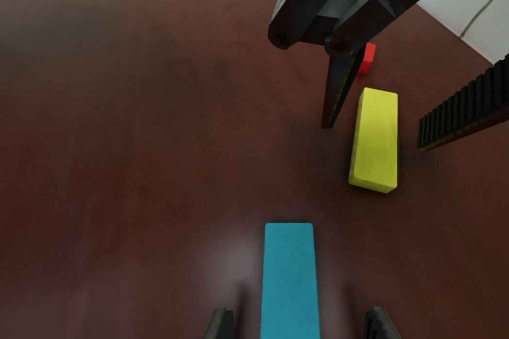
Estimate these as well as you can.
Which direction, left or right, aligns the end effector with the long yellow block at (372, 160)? right
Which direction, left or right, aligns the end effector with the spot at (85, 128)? left
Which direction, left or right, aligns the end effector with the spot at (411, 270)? right
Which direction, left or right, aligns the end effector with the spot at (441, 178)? right
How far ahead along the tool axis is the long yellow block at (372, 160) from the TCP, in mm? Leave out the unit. 64
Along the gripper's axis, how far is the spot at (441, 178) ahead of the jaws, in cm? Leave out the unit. 7.0
